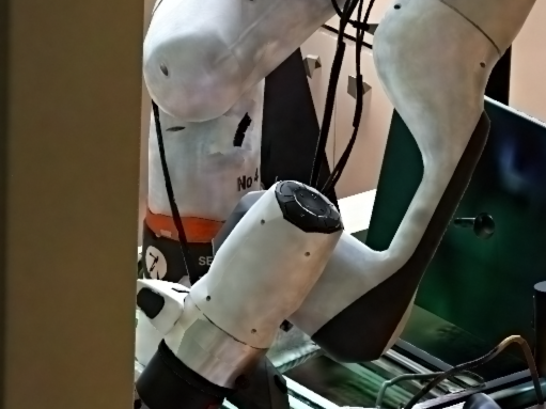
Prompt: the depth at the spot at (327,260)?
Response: around 3.71 meters

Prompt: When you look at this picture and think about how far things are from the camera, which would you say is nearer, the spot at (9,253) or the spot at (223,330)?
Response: the spot at (9,253)

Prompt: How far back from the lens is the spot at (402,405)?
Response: around 4.16 meters

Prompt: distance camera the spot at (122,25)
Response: around 2.85 meters

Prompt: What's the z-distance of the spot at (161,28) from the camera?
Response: around 4.01 meters

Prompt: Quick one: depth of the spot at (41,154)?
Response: around 2.84 meters

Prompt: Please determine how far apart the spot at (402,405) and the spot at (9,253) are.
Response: around 1.35 meters

